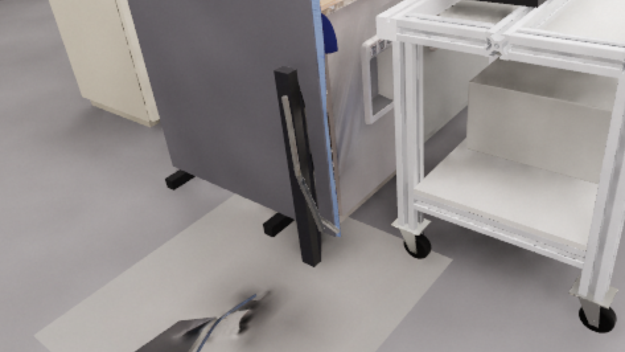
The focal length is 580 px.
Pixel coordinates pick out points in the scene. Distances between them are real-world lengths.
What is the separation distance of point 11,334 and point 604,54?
1.195m

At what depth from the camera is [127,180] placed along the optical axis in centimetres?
164.2

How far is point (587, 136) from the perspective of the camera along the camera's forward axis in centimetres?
105.0

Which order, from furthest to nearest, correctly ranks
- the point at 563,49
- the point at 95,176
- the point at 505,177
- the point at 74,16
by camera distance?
the point at 74,16, the point at 95,176, the point at 505,177, the point at 563,49

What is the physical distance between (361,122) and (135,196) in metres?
0.671

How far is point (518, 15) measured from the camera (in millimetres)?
929

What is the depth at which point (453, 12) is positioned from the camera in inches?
42.68

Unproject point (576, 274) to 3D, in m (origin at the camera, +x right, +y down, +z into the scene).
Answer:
(0.529, 0.197, 1.164)

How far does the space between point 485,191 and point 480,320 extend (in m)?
0.243

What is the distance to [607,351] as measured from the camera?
3.308ft

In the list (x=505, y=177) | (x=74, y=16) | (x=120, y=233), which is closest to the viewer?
(x=505, y=177)

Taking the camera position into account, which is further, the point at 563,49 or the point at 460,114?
the point at 460,114

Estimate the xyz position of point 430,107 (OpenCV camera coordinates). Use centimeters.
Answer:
(32.2, -18.7, 158.4)

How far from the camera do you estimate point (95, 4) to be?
1710 millimetres

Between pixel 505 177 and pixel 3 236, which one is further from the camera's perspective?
pixel 3 236

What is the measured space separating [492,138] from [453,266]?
27.8cm

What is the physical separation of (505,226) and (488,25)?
36.2cm

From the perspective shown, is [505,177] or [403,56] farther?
[505,177]

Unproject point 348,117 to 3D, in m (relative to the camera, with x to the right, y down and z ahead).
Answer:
(0.077, -0.127, 1.251)

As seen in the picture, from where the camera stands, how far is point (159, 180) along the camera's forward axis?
5.328ft

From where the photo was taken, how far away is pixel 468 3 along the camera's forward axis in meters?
1.120

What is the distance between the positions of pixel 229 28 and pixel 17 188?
35.53 inches

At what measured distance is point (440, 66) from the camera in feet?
5.130
